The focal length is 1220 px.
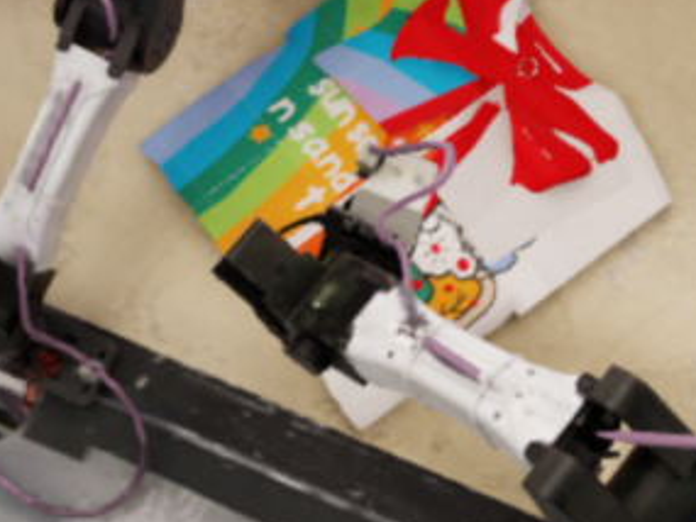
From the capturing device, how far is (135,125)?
125.6cm

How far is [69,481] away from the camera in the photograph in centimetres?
114.2

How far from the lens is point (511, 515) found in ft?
3.738

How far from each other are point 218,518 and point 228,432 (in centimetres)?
8.1

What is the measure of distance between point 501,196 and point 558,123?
0.097 metres

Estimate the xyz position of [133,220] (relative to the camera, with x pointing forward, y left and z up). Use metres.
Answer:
(1.226, 0.217, 0.041)

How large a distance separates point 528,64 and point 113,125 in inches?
16.80

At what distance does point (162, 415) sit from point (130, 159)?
27.0cm

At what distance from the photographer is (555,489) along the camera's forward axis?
2.292ft

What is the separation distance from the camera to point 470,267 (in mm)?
1192

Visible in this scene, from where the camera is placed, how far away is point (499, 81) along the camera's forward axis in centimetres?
123.2

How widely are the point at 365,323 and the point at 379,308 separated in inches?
0.56

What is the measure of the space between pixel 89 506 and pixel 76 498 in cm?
1.4

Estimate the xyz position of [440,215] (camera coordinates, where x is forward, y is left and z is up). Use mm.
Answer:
(1205, -90, 44)

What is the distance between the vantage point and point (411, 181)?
965 millimetres

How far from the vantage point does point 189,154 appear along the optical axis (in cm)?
122.8

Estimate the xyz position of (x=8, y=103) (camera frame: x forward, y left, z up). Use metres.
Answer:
(1.263, 0.355, 0.165)

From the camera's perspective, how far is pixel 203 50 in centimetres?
128.1
